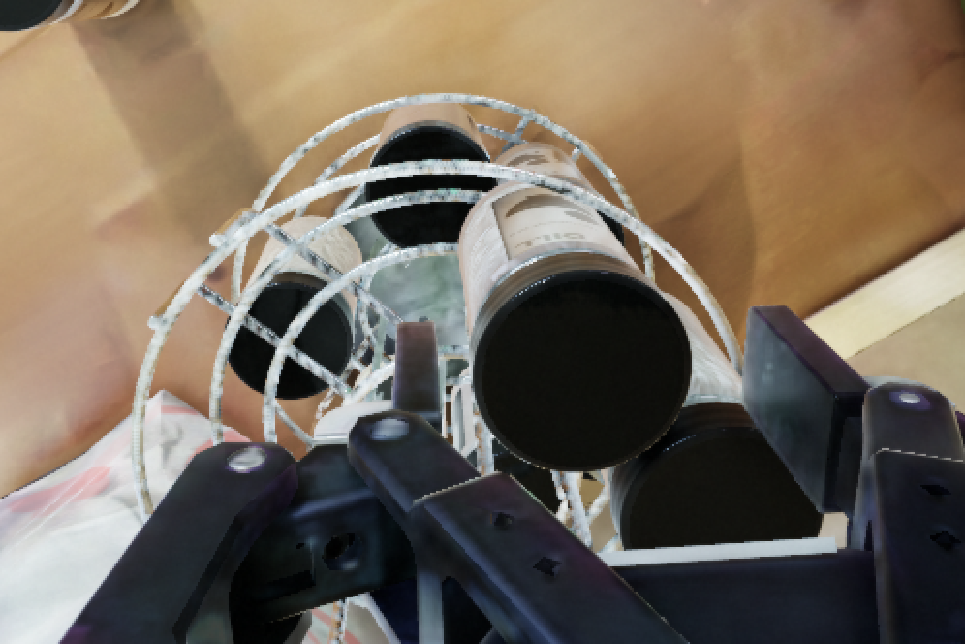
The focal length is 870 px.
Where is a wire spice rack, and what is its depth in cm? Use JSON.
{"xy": [421, 291], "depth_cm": 40.4}
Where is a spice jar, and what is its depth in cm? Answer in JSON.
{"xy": [535, 309], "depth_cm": 17.0}
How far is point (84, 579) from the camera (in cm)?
30.9
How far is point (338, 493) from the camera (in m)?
0.114
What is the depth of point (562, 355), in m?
0.173
